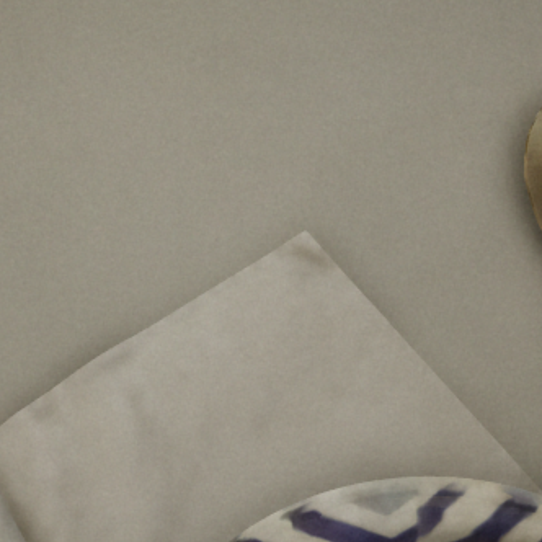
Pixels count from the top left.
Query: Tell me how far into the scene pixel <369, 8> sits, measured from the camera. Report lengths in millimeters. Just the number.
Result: 286
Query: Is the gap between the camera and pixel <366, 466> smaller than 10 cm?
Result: Nope.
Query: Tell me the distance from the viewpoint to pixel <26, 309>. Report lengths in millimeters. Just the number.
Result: 273
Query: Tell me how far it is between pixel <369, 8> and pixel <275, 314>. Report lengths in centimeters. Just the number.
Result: 9.5
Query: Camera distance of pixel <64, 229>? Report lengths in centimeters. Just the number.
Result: 27.8
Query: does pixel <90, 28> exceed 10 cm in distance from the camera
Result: Yep.
